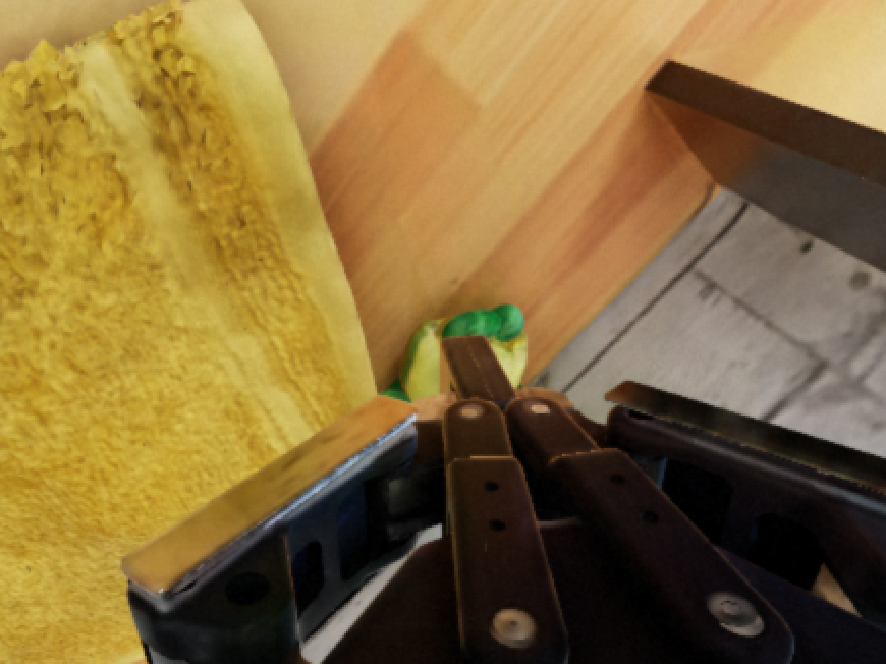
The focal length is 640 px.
Q1. Would a move to the left bring the gripper in line with the point at (728, 19)?
A1. no

Q2. Would a move to the left bring the gripper in line with the point at (783, 33)?
A2. no

Q3. Would a move to the left bring the gripper in line with the point at (510, 127)?
A3. no

Q4. To get the point at (783, 33) straight ahead of the gripper, up or down in its camera view?
A4. up

Q5. Distance the end effector must still advance to come level with the point at (510, 127) (millimeters)?
A5. 26 mm

Q6. In gripper-forward terms, how far away is the point at (728, 19) from the tips (millimeters)?
A6. 35 mm

